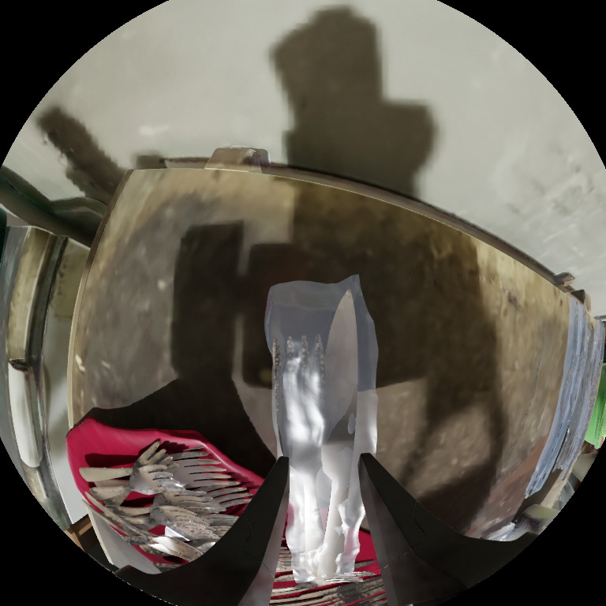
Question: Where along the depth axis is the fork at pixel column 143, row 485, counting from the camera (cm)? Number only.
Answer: 9.3

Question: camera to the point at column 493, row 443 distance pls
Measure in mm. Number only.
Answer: 112

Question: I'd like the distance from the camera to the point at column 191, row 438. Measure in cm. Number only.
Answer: 8.7

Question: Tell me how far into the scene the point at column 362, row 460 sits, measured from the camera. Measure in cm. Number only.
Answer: 7.7

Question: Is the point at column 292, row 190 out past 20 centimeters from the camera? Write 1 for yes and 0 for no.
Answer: 0

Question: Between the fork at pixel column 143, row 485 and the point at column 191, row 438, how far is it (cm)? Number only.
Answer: 8.3

